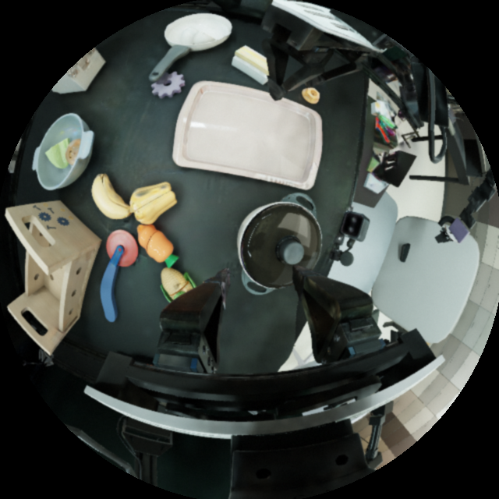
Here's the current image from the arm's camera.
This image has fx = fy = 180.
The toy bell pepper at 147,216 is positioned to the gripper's left.
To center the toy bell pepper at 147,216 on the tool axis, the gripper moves 0.132 m left and 0.033 m up.
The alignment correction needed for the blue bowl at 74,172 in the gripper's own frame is 0.253 m left and 0.113 m up.
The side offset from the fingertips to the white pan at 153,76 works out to 0.145 m left.
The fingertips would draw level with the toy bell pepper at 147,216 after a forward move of 0.062 m.
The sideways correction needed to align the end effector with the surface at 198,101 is 0.086 m left.
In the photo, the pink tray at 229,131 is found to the left of the gripper.
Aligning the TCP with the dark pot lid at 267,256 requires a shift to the right.
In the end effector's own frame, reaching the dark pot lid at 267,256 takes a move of 0.011 m right, 0.020 m down and 0.057 m forward.
